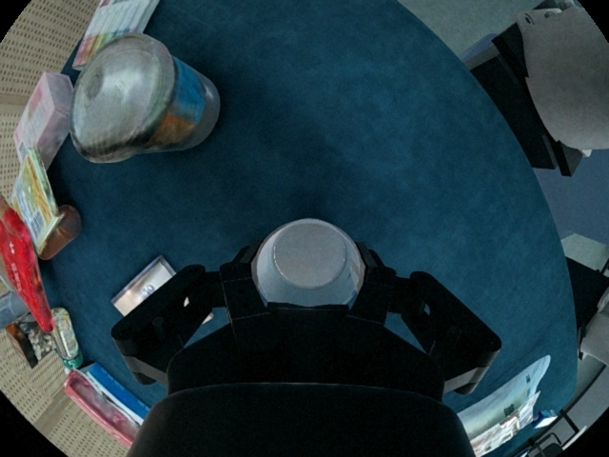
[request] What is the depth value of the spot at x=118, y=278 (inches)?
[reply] Close to 7.9 inches.
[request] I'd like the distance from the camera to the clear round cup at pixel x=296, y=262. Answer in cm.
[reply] Looks like 17.5 centimetres.
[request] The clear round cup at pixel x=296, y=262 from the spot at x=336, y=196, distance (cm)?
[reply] Estimated: 5.6 centimetres.
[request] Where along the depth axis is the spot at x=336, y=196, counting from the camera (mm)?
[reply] Maybe 179 millimetres.
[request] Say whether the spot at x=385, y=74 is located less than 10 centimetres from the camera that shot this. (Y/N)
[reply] N
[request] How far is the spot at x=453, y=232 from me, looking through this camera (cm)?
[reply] The spot at x=453, y=232 sits about 18.3 centimetres away.
